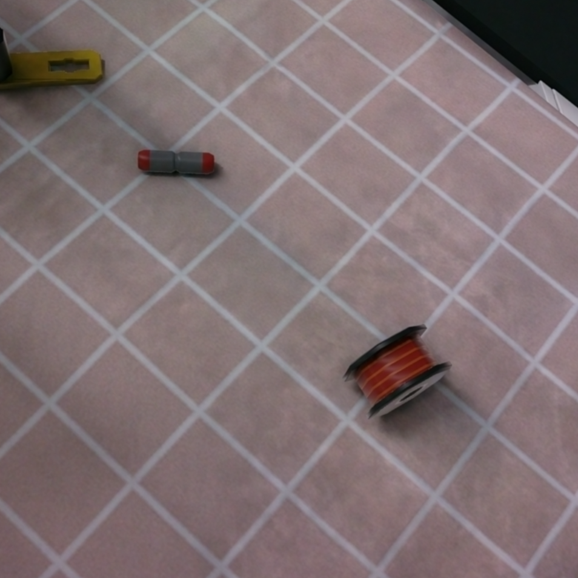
Can you estimate how far the small grey cylinder seen at (173, 160) is from the spot at pixel (23, 55)?
=> 93 mm
Give the 3D distance separating the coil seen at (380, 368) and the flat yellow bar seen at (31, 73).
=> 217 mm
Tell me if the small grey cylinder seen at (173, 160) is beyond 800 mm from the camera. Answer yes or no.
=> no
Range to the spot at pixel (205, 305)?
=> 371 mm
Between the coil seen at (380, 368) and the flat yellow bar seen at (31, 73), which is further from where the shot was taken?
=> the flat yellow bar
How far is the spot at pixel (53, 351) away from the spot at pixel (205, 305)?
=> 67 mm
